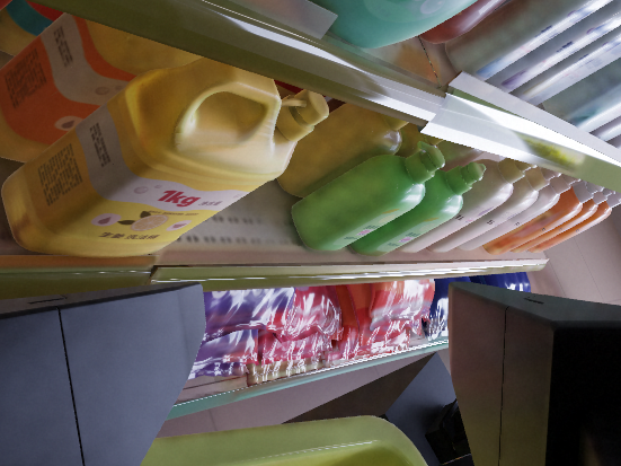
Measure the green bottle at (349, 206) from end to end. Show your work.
Physical span ≈ 15.0 cm
Opposite edges: (299, 235), (409, 173)
Span in the image = √((409 − 299)² + (235 − 173)²) = 126 px
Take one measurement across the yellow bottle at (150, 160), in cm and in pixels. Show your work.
Physical span ≈ 22.8 cm
Opposite edges: (18, 243), (274, 84)
Span in the image = √((274 − 18)² + (243 − 84)²) = 301 px
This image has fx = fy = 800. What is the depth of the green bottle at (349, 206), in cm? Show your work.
Depth = focal length × physical span / span in the image = 800 × 15.0 / 126 = 95.2 cm
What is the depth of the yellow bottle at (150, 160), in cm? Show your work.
Depth = focal length × physical span / span in the image = 800 × 22.8 / 301 = 60.6 cm
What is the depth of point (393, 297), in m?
1.502
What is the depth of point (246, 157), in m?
0.601
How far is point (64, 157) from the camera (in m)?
0.578
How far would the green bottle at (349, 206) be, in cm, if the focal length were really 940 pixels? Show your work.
Depth = focal length × physical span / span in the image = 940 × 15.0 / 126 = 111.9 cm
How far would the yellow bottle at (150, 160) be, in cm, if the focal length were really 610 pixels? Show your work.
Depth = focal length × physical span / span in the image = 610 × 22.8 / 301 = 46.2 cm
